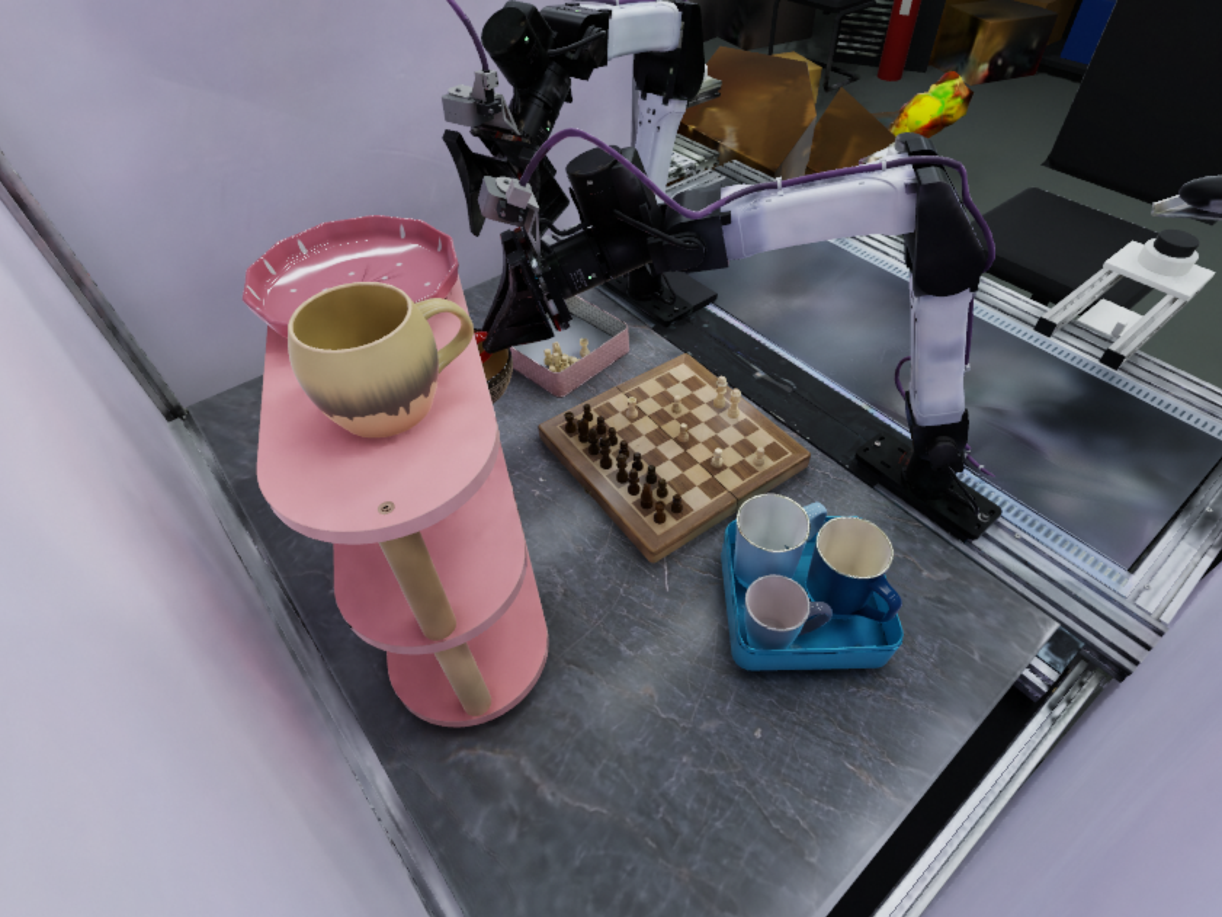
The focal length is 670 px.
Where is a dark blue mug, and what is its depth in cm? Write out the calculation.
Position in the image: (846, 590)
Opposite edges: (851, 617), (860, 519)
Size in the image = sqrt((860 - 851)^2 + (617 - 519)^2) = 98 px
Physical size ≈ 11.6 cm
Depth = focal length * physical size / size in the image = 670 * 11.6 / 98 = 79.3 cm
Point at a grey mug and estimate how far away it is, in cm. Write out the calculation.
Position in the image: (772, 619)
Opposite edges: (788, 578), (788, 646)
Size in the image = 646 - 578 = 68 px
Physical size ≈ 7.4 cm
Depth = focal length * physical size / size in the image = 670 * 7.4 / 68 = 72.9 cm
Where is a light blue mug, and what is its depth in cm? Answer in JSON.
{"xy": [772, 535], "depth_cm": 85.2}
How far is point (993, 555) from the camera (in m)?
0.88
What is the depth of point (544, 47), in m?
0.77
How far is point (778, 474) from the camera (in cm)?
94.3
